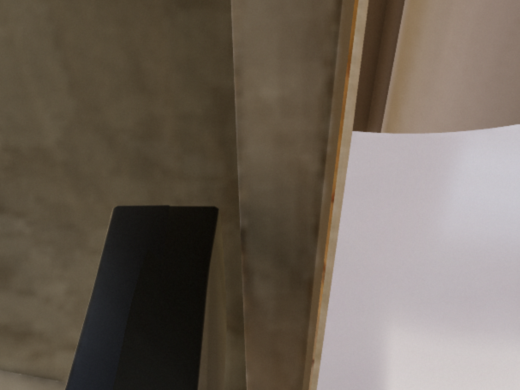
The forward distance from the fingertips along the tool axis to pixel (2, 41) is 22.0 centimetres.
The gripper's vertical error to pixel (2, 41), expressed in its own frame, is 4.9 centimetres down.
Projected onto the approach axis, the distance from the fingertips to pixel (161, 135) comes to 21.9 centimetres.
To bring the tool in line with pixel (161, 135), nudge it left.
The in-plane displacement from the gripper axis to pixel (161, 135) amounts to 3.4 centimetres left and 9.8 centimetres down.
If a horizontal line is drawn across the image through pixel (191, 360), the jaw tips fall above it.
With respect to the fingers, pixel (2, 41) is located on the left.
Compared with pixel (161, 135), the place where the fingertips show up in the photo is lower.
